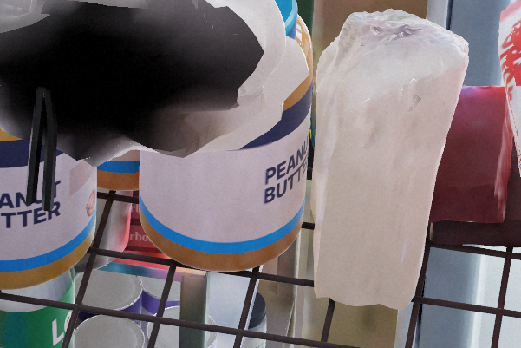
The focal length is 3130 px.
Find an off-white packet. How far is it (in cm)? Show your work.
Position in the image: (359, 186)
Edges: (338, 301), (404, 12)
Span in the image = sqrt((404 - 338)^2 + (301 - 12)^2) = 296 px
Real span ≈ 20.8 cm
Depth = focal length * real span / span in the image = 3130 * 20.8 / 296 = 219.9 cm
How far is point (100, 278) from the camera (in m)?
3.314
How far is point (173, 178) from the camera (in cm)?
205.2
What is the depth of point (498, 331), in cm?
205.8
